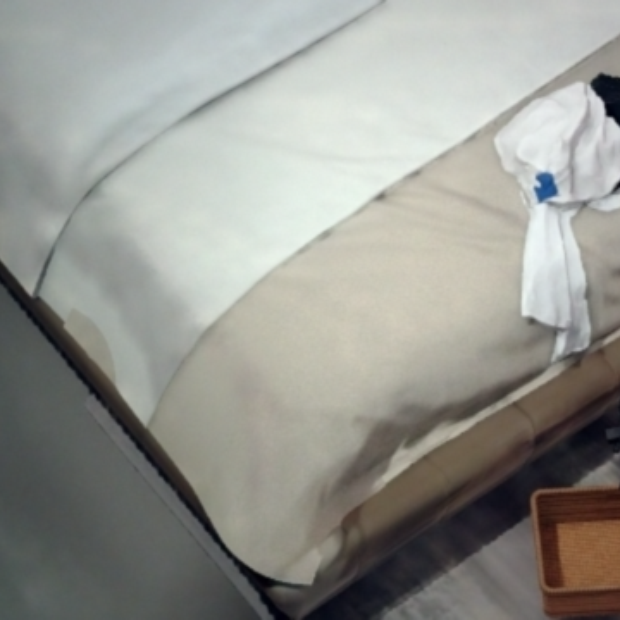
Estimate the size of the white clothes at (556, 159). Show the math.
Physical size ≈ 23.6 cm
Edges: (521, 184), (613, 120)
Apparent size = √((613 − 521)² + (184 − 120)²) = 112 px
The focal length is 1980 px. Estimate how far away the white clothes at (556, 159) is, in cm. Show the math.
Depth = focal length × physical size ÷ apparent size = 1980 × 23.6 ÷ 112 = 417.2 cm
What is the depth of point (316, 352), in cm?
395.3
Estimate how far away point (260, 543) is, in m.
3.871
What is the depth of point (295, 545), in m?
3.907
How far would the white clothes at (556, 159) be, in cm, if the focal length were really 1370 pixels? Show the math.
Depth = focal length × physical size ÷ apparent size = 1370 × 23.6 ÷ 112 = 288.7 cm
